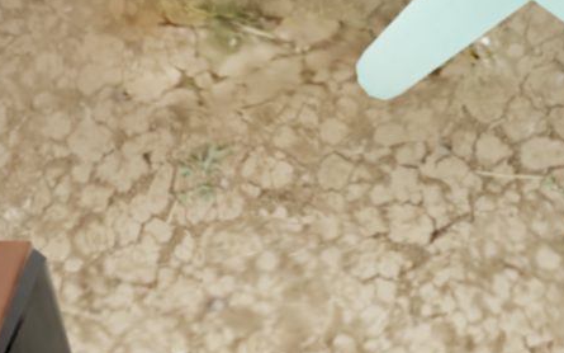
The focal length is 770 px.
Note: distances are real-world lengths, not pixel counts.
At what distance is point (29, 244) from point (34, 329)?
1.0 cm

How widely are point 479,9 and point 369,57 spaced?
0.20 meters

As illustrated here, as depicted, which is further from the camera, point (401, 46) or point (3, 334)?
point (401, 46)

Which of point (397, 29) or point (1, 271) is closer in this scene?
point (1, 271)

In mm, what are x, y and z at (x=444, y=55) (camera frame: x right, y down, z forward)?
(144, -107, 688)

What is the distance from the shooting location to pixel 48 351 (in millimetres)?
83

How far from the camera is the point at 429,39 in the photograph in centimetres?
67.0

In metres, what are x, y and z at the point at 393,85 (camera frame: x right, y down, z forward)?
(0.113, -0.092, 0.783)

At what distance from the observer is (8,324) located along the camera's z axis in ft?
0.25

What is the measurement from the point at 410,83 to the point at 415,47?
0.272 feet

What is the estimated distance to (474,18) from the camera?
61.0cm

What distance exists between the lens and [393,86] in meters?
0.79

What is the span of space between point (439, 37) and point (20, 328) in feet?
2.02

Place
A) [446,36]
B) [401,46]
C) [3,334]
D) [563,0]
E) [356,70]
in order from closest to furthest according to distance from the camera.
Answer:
[3,334] → [563,0] → [446,36] → [401,46] → [356,70]

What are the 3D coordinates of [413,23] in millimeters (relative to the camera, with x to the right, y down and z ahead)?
(115, -133, 677)

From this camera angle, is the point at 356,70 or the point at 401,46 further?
the point at 356,70

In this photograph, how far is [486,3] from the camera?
1.915 feet

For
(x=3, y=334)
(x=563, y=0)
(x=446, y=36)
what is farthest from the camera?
(x=446, y=36)

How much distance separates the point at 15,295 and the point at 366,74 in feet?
2.42

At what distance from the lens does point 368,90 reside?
819 millimetres

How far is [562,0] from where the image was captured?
53.5 cm

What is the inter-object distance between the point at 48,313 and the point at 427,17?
0.60m

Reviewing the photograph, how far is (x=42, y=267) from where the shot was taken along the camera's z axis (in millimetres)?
81
